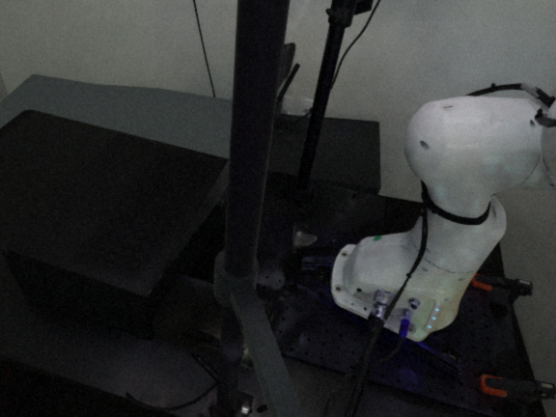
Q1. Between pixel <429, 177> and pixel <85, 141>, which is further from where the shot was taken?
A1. I think pixel <85, 141>.

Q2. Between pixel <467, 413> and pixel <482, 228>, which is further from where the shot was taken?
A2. I think pixel <467, 413>.

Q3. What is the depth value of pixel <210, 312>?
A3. Roughly 27.9 in.

